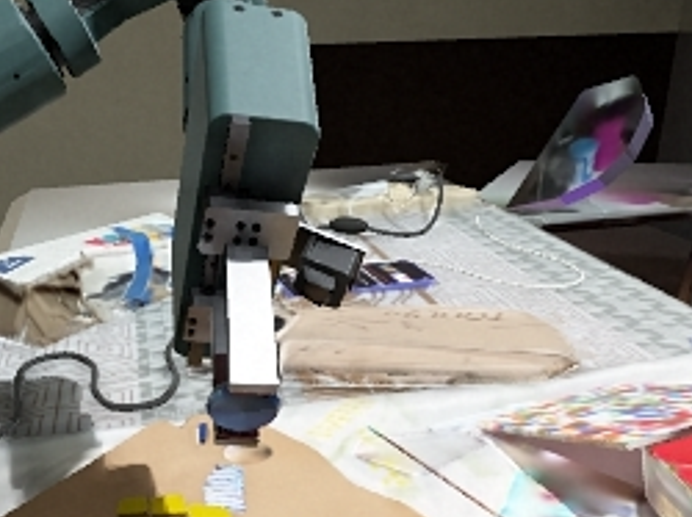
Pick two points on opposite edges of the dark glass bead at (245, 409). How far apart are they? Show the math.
True size: about 2.8 cm
Edge pixels: (207, 401), (276, 416)
Size in pixels = sqrt((276 - 207)^2 + (416 - 401)^2) = 71 px
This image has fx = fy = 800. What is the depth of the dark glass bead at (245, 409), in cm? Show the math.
Distance from the camera = focal length * true size / size in pixels = 800 * 2.8 / 71 = 31.5 cm
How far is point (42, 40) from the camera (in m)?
0.420
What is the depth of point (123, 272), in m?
0.807
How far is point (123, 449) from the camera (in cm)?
55.0
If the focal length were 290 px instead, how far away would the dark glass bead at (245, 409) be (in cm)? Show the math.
Distance from the camera = focal length * true size / size in pixels = 290 * 2.8 / 71 = 11.4 cm
